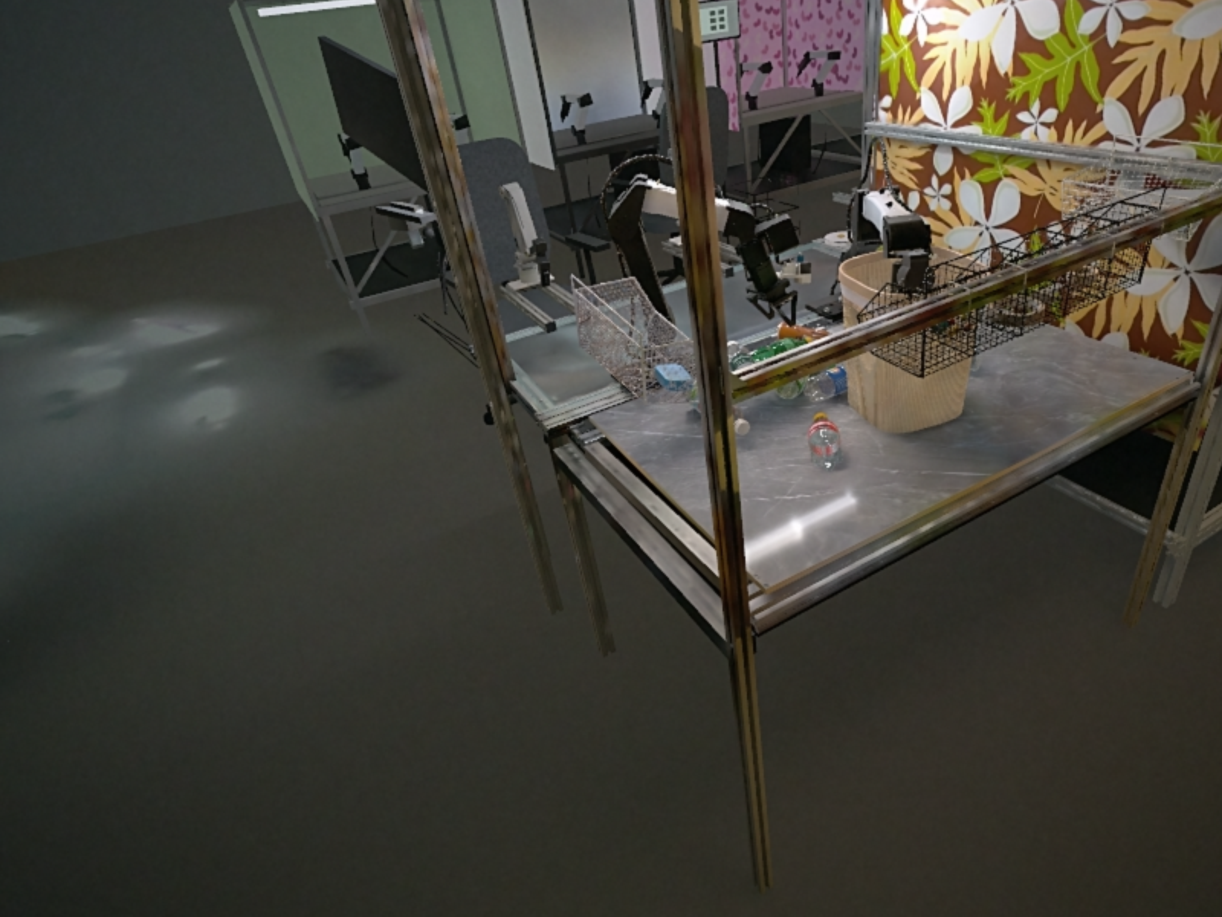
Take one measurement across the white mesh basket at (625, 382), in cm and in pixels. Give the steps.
Real size ≈ 28.6 cm
Edges: (572, 275), (690, 403)
Size in the image = sqrt((690 - 572)^2 + (403 - 275)^2) = 174 px
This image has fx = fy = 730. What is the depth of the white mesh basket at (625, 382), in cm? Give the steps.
Distance from the camera = focal length * real size / size in the image = 730 * 28.6 / 174 = 120.0 cm
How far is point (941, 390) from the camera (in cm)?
142.3
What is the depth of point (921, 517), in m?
1.258
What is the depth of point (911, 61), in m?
1.909
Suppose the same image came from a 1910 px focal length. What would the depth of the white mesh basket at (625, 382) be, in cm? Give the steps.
Distance from the camera = focal length * real size / size in the image = 1910 * 28.6 / 174 = 313.9 cm
